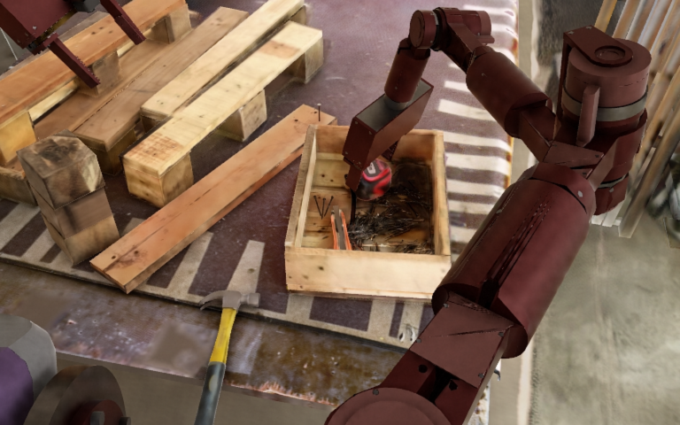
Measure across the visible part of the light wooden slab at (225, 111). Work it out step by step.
Actual size ≈ 12.9 cm
Edge pixels: (205, 85), (246, 138)
Apparent size = √((246 − 205)² + (138 − 85)²) = 67 px
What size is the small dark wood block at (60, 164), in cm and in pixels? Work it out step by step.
Actual size ≈ 10.6 cm
Edge pixels: (47, 138), (77, 199)
Apparent size = √((77 − 47)² + (199 − 138)²) = 68 px
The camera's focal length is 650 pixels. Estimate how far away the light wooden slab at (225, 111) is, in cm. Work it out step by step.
Distance = focal length × actual size ÷ apparent size = 650 × 12.9 ÷ 67 = 125.1 cm
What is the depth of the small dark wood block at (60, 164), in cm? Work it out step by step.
Distance = focal length × actual size ÷ apparent size = 650 × 10.6 ÷ 68 = 101.3 cm
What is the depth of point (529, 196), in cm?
49.2
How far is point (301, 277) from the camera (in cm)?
99.2
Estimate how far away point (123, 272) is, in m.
1.035
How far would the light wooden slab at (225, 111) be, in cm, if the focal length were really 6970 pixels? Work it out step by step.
Distance = focal length × actual size ÷ apparent size = 6970 × 12.9 ÷ 67 = 1342.0 cm
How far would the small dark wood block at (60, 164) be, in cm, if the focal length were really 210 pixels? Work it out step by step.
Distance = focal length × actual size ÷ apparent size = 210 × 10.6 ÷ 68 = 32.7 cm
